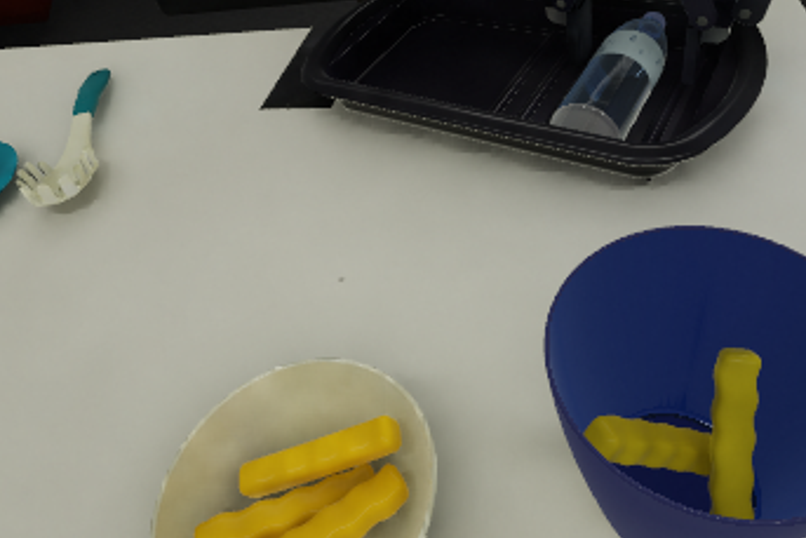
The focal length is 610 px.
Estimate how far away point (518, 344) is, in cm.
24.3
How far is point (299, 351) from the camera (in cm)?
25.5
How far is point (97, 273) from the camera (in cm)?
30.6
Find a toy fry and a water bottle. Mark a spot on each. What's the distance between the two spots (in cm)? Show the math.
Toy fry: at (727, 473), depth ≈ 17.5 cm
Water bottle: at (590, 102), depth ≈ 28.6 cm
Offset across the image ≈ 12.5 cm
Depth offset = 28.6 - 17.5 = 11.1 cm
Straight-line distance = √(offset across the image² + depth offset²) = √(12.5² + 11.1²) = 16.7 cm
